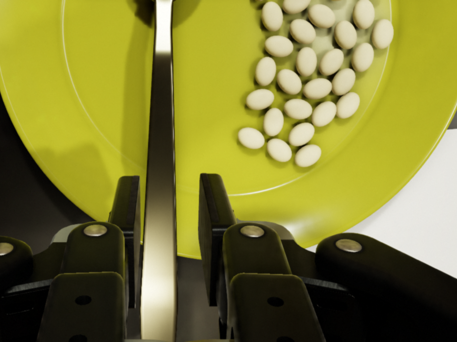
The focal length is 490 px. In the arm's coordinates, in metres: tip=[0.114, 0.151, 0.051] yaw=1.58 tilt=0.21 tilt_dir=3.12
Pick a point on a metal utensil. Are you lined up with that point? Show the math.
Metal utensil: pixel (163, 316)
Where the gripper would land: (166, 178)
Gap right in the picture ≈ -0.002 m
Gap up in the picture ≈ -0.059 m
Picture right, in the arm's axes = (cos(yaw), sin(yaw)) = (cos(1.58), sin(1.58)) = (-0.009, 1.000)
Picture up, in the arm's axes = (-sin(yaw), cos(yaw)) = (-1.000, -0.009)
Move = gap right * picture right + gap up * picture up = -0.002 * (-0.009, 1.000) + (-0.059) * (-1.000, -0.009) = (0.059, -0.001) m
New position = tip + move = (0.114, 0.151) + (0.059, -0.001) = (0.173, 0.150) m
Length of the move = sqrt(0.059^2 + (-0.001)^2) = 0.059 m
Lined up (within 0.02 m)? 0.059 >= 0.02, so no
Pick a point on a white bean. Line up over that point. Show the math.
White bean: pixel (291, 82)
Where the gripper would land: (166, 178)
Gap right in the picture ≈ 0.051 m
Gap up in the picture ≈ 0.039 m
Picture right, in the arm's axes = (cos(yaw), sin(yaw)) = (cos(1.58), sin(1.58)) = (-0.009, 1.000)
Picture up, in the arm's axes = (-sin(yaw), cos(yaw)) = (-1.000, -0.009)
Move = gap right * picture right + gap up * picture up = 0.051 * (-0.009, 1.000) + 0.039 * (-1.000, -0.009) = (-0.039, 0.051) m
New position = tip + move = (0.114, 0.151) + (-0.039, 0.051) = (0.075, 0.202) m
Length of the move = sqrt((-0.039)^2 + 0.051^2) = 0.064 m
Lined up before moving (within 0.02 m)? 0.064 >= 0.02, so no
